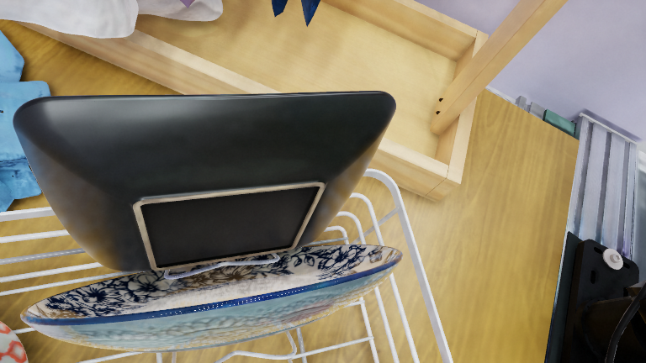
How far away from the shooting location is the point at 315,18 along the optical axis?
20.71 inches

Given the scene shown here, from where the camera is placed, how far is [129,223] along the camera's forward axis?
222 mm

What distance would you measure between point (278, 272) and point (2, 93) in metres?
0.293

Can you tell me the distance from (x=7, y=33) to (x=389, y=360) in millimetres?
506

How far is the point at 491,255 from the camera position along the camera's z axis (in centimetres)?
44.5

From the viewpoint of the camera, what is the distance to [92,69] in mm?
425

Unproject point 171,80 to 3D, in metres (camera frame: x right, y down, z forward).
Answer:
(-0.159, -0.106, 0.422)

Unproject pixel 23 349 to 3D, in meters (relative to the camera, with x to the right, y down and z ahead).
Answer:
(-0.213, 0.120, 0.286)

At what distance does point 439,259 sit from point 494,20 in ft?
1.073

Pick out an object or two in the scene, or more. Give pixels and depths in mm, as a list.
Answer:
- white wire dish rack (448, 358): 265 mm
- blue plate (278, 291): 161 mm
- black square plate (207, 154): 195 mm
- dark blue cloth (309, 13): 319 mm

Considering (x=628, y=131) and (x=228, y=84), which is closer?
(x=228, y=84)

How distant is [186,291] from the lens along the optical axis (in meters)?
0.310

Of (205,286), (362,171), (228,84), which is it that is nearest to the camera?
(362,171)

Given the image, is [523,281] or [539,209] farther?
[539,209]

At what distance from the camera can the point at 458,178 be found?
413 millimetres

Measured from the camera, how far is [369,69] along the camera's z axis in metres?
0.511

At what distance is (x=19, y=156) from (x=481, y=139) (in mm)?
490

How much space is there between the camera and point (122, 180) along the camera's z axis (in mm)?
190
